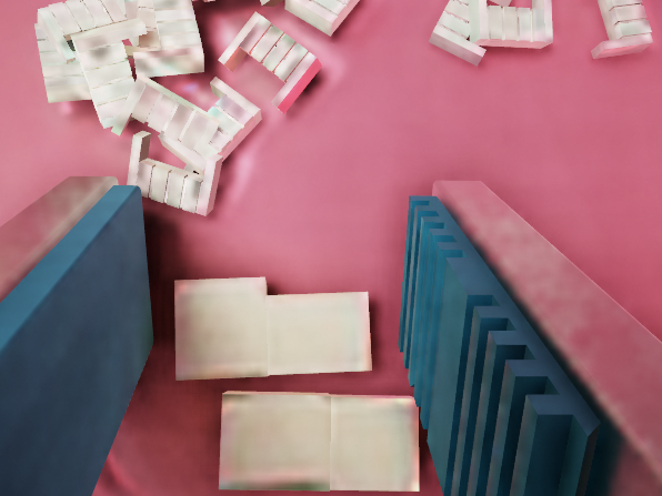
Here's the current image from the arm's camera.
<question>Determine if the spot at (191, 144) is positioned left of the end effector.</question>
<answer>Yes</answer>
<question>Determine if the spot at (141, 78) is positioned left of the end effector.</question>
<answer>Yes</answer>
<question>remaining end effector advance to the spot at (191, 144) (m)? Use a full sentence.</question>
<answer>The approach-axis offset between the TCP and the spot at (191, 144) is 0.01 meters.</answer>
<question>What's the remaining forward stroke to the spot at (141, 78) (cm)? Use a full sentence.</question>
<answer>The spot at (141, 78) lies ahead of the gripper tips, along the gripper axis, by 1 centimeter.</answer>
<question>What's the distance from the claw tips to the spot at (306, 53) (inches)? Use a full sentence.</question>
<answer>The Euclidean distance from the gripper fingertips to the spot at (306, 53) is 1 inch.</answer>
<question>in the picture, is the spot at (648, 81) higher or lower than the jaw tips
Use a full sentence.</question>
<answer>In the picture, the spot at (648, 81) appears higher than the jaw tips.</answer>
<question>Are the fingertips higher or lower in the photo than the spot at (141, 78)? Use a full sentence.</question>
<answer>The fingertips are lower in the photo.</answer>
